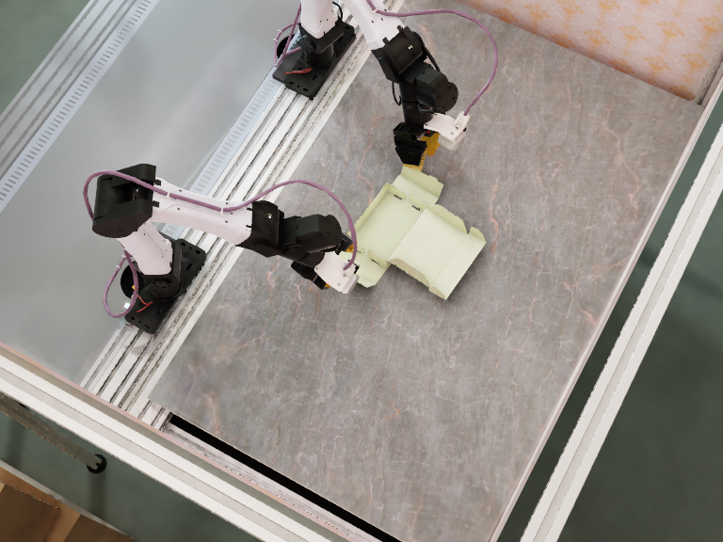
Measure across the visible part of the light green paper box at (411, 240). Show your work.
Actual span ~ 24.8 cm
Edges: (366, 208), (462, 276)
Apparent span = sqrt((462 - 366)**2 + (276 - 208)**2) = 118 px
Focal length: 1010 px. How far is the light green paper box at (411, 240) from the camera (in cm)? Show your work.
Distance from the camera = focal length * actual span / apparent span = 1010 * 24.8 / 118 = 212.3 cm
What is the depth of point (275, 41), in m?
2.21
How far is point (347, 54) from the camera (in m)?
2.23
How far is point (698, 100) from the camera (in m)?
2.14
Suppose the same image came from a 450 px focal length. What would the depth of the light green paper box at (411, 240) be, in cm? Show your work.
Distance from the camera = focal length * actual span / apparent span = 450 * 24.8 / 118 = 94.6 cm
